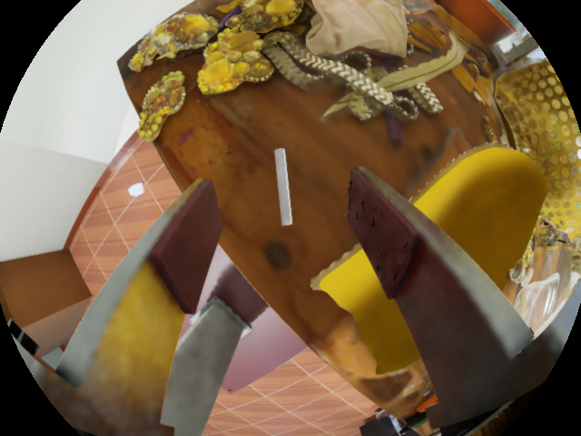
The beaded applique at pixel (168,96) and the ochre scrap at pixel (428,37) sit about 28.8 centimeters from each other.
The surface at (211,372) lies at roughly 38.2 centimeters from the camera.
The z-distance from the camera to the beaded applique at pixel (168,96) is 14.0 centimeters.
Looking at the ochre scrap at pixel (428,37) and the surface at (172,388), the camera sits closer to the ochre scrap at pixel (428,37).
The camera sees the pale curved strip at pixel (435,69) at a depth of 12.1 centimeters.
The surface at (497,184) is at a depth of 11.8 centimeters.
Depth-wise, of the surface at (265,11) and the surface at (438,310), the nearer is the surface at (438,310).
